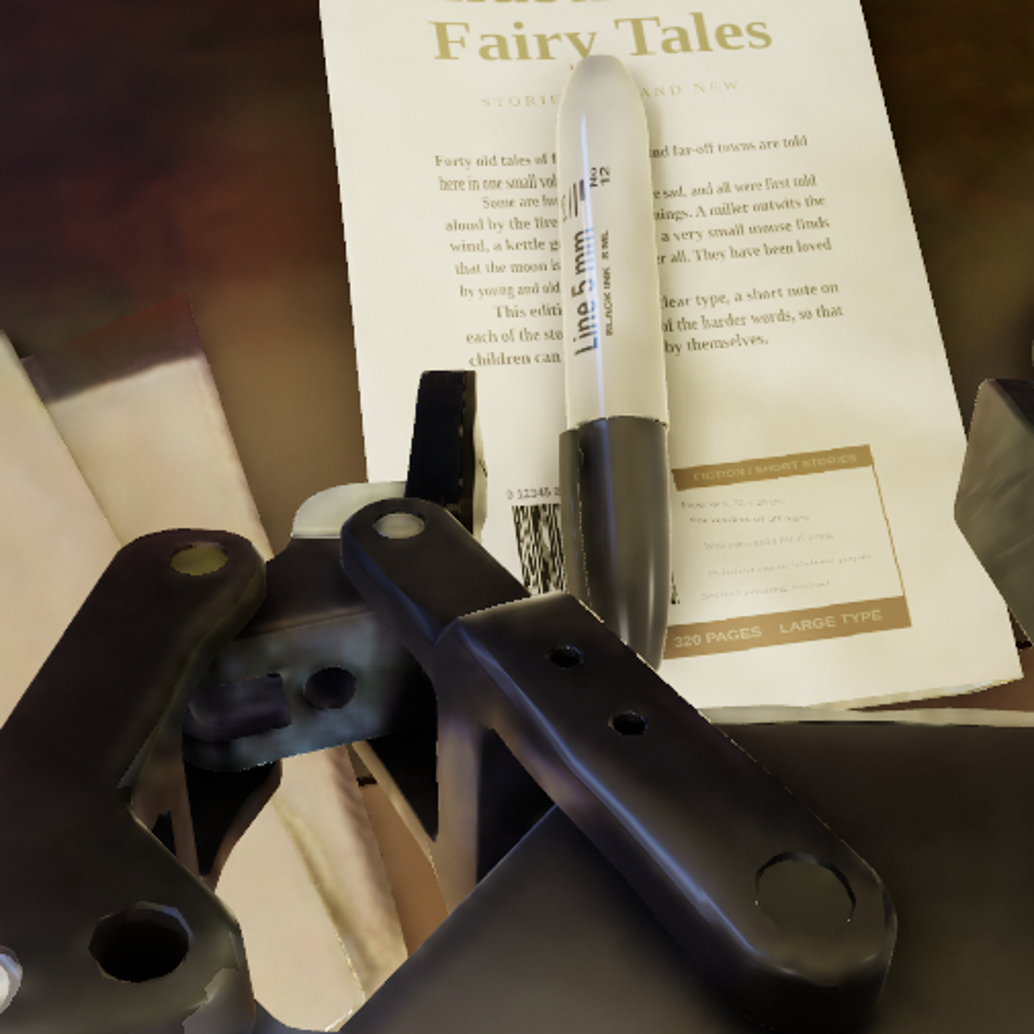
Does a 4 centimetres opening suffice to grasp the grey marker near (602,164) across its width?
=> Yes
